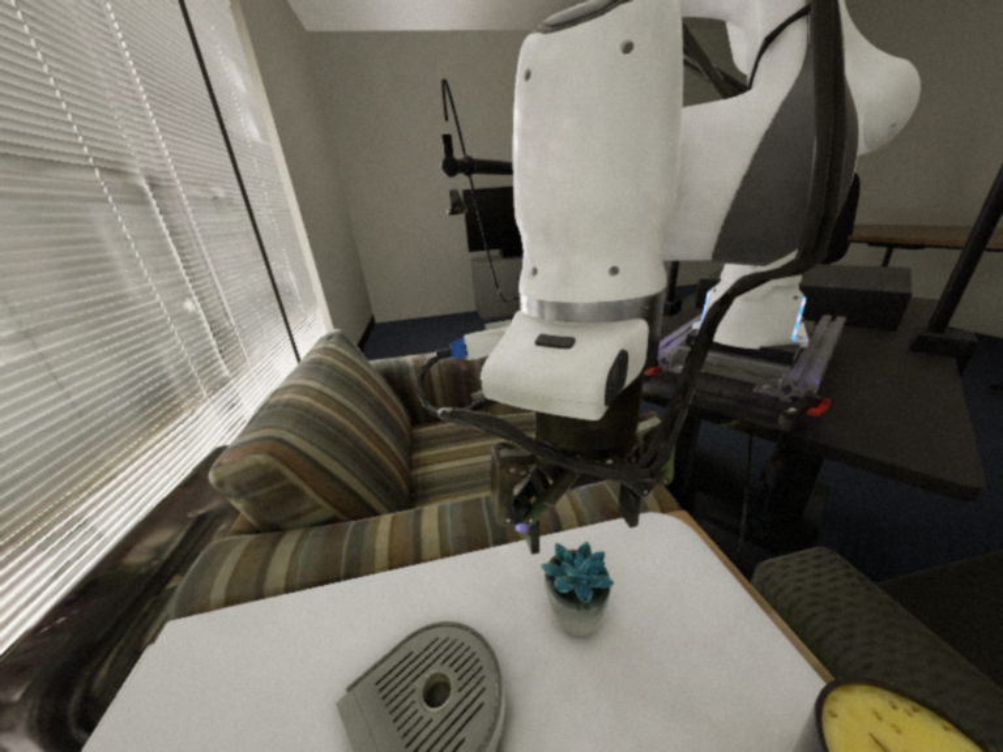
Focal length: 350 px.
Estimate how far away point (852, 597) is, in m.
0.406
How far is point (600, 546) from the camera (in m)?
0.425
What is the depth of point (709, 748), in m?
0.264
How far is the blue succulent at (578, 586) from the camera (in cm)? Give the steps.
True size ~ 6.2 cm
Endpoints: (545, 593), (612, 580)
Apparent size = sqrt((612 - 545)**2 + (593 - 580)**2) = 68 px
Depth = focal length * true size / apparent size = 350 * 6.2 / 68 = 31.9 cm
